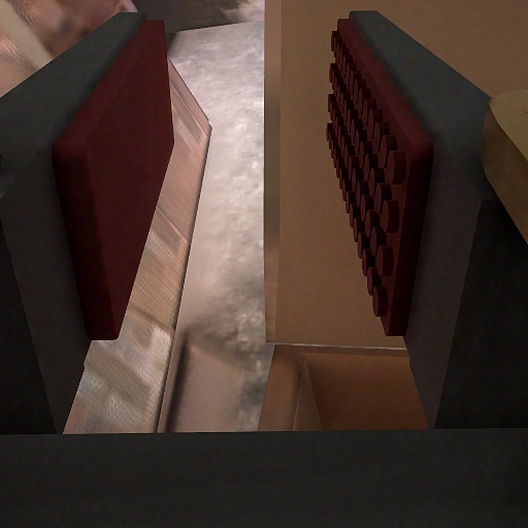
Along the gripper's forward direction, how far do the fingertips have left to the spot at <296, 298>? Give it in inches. In the gripper's forward direction, the gap from the tips to the spot at <296, 298> measures 0.8 in.
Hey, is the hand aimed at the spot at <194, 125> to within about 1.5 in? No.
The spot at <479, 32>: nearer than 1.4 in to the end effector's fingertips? No.
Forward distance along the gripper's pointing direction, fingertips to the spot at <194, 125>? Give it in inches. The approach-axis offset between the TCP and the spot at <194, 125> is 8.3 in.
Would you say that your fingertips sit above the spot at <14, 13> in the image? No.
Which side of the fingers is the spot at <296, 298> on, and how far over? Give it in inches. The sideways correction needed to align the end effector with the spot at <296, 298> is 0.4 in to the right.
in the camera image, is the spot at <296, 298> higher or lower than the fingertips In the camera image, the spot at <296, 298> appears lower than the fingertips.
